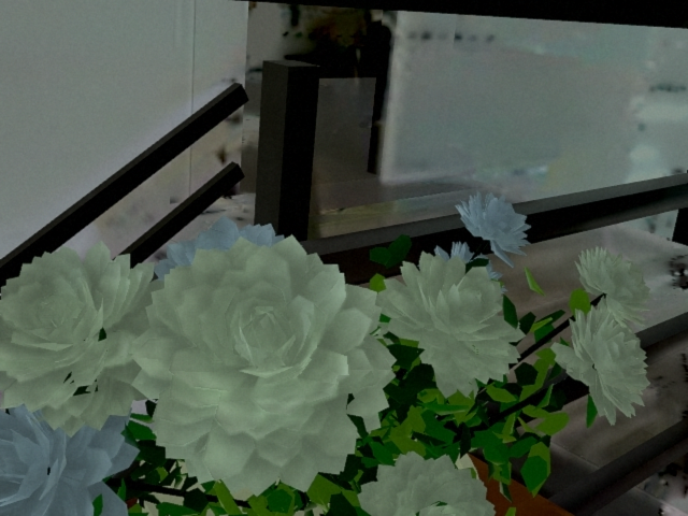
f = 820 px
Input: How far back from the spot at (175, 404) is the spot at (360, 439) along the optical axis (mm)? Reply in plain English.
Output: The front-to-back separation from the spot at (175, 404) back to the spot at (360, 439) is 67 millimeters.
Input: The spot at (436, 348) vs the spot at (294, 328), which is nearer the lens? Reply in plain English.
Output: Of the spot at (436, 348) and the spot at (294, 328), nearest the camera position is the spot at (294, 328).
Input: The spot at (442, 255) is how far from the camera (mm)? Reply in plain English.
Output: The distance between the camera and the spot at (442, 255) comes out to 269 millimeters.
